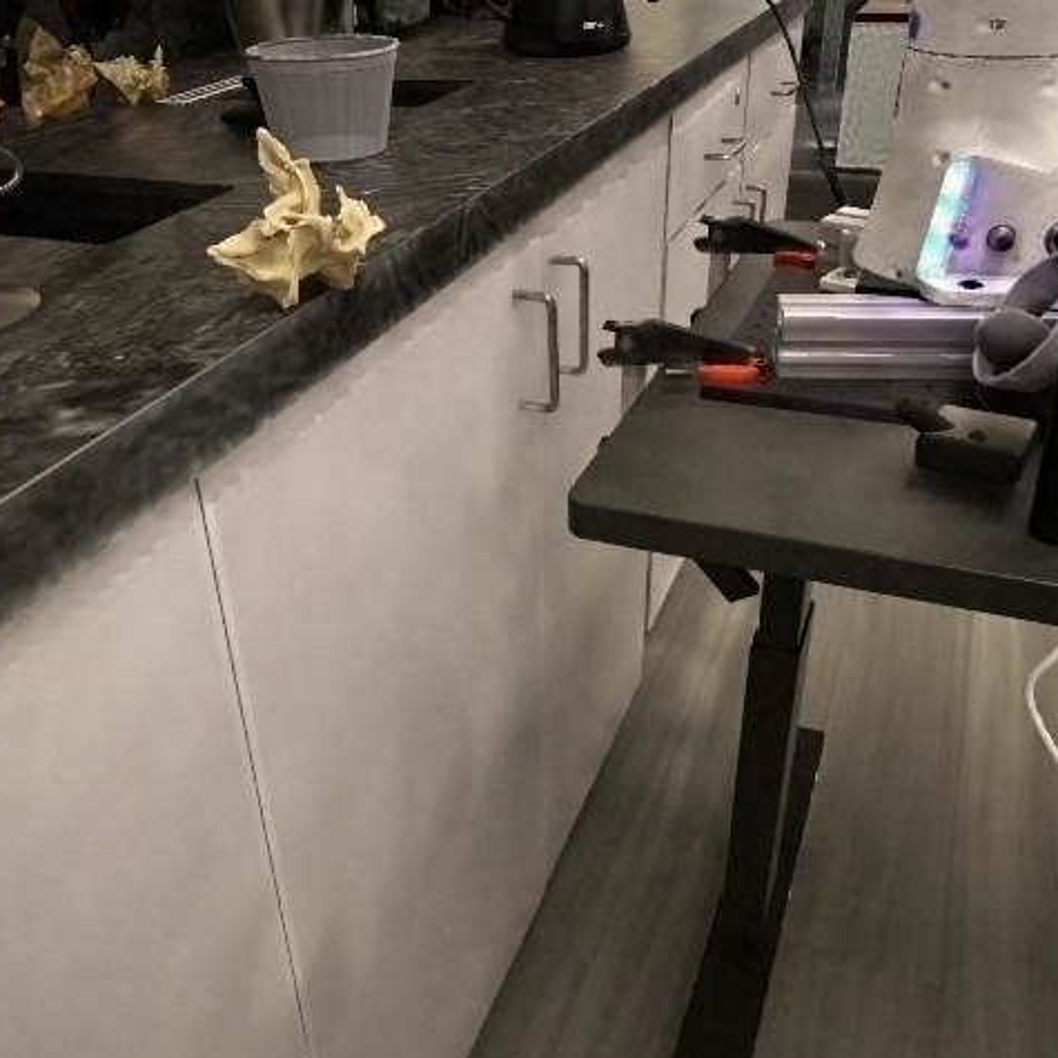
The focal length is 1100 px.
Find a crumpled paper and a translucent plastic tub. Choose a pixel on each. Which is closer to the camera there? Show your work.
Crumpled paper: at (128, 72), depth ≈ 107.8 cm
Translucent plastic tub: at (346, 81), depth ≈ 80.4 cm
Compare the depths: 80.4 < 107.8
Answer: translucent plastic tub
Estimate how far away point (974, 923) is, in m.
1.248
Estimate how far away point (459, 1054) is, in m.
1.094
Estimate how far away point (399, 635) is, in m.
0.778
